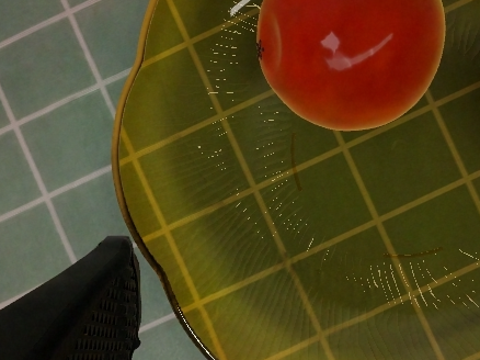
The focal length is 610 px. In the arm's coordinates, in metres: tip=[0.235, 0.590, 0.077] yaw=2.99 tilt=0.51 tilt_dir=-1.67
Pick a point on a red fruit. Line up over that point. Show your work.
Red fruit: at (380, 57)
Where the gripper would land: (326, 247)
Error right in the picture ≈ 0.018 m
Error up in the picture ≈ 0.070 m
Picture right, in the arm's axes = (cos(yaw), sin(yaw)) = (cos(2.99), sin(2.99)) = (-0.989, 0.151)
Picture up, in the arm's axes = (-sin(yaw), cos(yaw)) = (-0.151, -0.989)
Move = error right × picture right + error up × picture up = 0.018 × (-0.989, 0.151) + 0.070 × (-0.151, -0.989) = (-0.028, -0.067) m
Goal = tip + move = (0.235, 0.590) + (-0.028, -0.067) = (0.207, 0.523) m
Length of the move = √((-0.028)² + (-0.067)²) = 0.073 m
Lined up already (within 0.02 m)? 0.073 ≥ 0.02, so no
